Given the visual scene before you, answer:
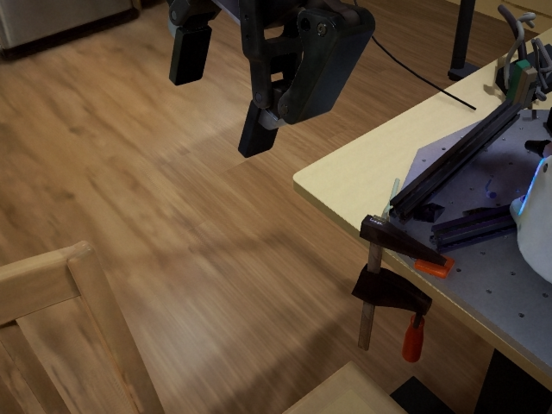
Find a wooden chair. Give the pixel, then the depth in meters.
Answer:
(39,277), 0.660 meters

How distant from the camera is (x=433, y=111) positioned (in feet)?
2.941

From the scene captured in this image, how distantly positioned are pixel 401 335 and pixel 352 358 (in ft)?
0.509

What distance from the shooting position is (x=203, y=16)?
330 mm

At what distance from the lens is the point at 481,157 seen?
0.781 metres

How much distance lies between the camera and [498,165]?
767mm

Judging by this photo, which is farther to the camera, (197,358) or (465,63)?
(197,358)

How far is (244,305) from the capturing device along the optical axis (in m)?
1.694

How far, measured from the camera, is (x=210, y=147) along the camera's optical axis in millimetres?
2298

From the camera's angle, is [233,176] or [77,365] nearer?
[77,365]

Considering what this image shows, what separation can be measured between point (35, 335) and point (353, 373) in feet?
4.262

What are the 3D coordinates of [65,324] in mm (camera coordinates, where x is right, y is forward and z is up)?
(-613, 1683, -344)

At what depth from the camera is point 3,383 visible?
0.694m

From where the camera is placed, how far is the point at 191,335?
1625 millimetres

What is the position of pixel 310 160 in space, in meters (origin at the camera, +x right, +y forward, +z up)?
(0.130, 2.194, 0.176)

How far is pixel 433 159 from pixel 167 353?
1061 millimetres

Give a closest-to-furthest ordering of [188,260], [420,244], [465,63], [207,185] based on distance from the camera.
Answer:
[420,244] < [465,63] < [188,260] < [207,185]

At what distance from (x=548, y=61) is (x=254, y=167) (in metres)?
1.390
